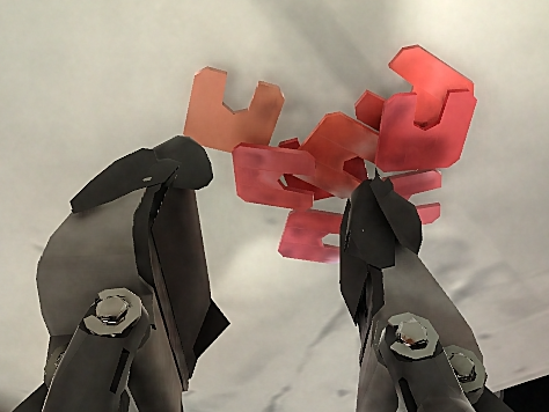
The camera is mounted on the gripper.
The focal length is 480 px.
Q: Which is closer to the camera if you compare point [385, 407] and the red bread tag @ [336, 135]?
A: point [385, 407]
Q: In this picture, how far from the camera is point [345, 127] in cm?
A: 12.3 centimeters
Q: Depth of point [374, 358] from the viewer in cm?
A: 8.4 centimeters
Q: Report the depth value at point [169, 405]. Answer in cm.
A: 9.4 centimeters
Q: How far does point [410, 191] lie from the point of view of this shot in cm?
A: 14.0 centimeters
